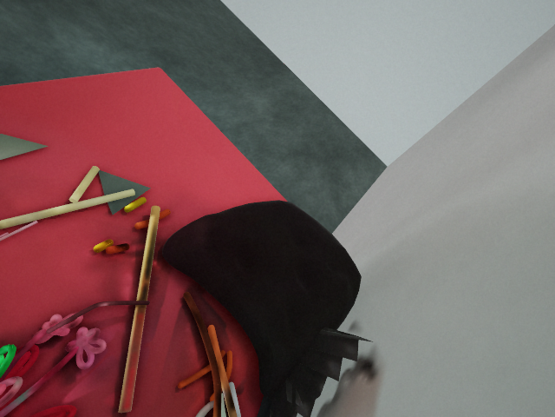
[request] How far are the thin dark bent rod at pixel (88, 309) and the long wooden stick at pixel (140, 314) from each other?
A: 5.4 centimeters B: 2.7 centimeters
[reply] A
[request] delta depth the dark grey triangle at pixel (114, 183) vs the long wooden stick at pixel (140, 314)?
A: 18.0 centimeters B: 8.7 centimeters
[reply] B
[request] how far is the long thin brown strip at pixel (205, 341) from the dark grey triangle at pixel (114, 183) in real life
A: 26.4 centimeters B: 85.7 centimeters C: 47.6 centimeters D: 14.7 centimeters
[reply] A
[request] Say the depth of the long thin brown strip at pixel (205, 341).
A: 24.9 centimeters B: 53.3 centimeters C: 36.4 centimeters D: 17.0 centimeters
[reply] C
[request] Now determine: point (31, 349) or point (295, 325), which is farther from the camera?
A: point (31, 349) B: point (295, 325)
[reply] B
